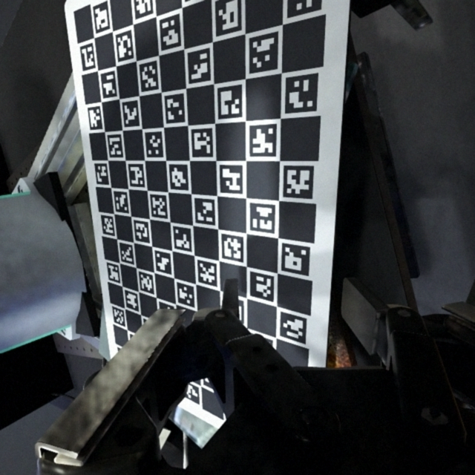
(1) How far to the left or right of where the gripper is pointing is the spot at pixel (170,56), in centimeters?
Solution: left 6.5 cm
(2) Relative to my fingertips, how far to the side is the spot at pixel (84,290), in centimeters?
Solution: left 17.8 cm
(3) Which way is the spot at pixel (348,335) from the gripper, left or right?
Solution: right
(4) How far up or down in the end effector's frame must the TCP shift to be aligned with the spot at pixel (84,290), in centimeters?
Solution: down 6.4 cm
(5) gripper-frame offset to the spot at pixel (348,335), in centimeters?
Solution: right 4.6 cm, down 4.5 cm and forward 2.8 cm
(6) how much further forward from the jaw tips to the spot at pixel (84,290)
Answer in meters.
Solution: 0.144 m
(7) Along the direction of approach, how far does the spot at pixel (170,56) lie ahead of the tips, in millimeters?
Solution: 48 mm
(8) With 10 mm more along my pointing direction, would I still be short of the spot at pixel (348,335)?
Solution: yes
